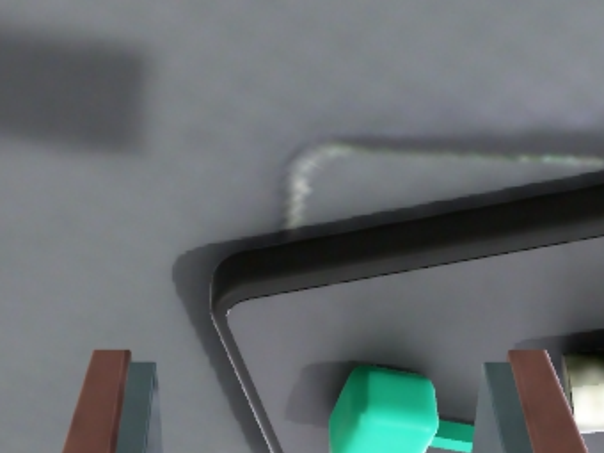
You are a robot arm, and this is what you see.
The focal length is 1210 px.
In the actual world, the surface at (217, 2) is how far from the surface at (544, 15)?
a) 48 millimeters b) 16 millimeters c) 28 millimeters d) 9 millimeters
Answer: a
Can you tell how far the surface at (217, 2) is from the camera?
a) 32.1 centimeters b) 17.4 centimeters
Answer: b
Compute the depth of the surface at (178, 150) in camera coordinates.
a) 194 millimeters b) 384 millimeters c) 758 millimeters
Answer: a
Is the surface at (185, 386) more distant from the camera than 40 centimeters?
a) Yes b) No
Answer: b
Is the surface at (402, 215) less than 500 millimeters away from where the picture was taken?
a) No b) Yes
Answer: b
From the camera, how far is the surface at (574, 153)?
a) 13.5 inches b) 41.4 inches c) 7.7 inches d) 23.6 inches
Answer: c
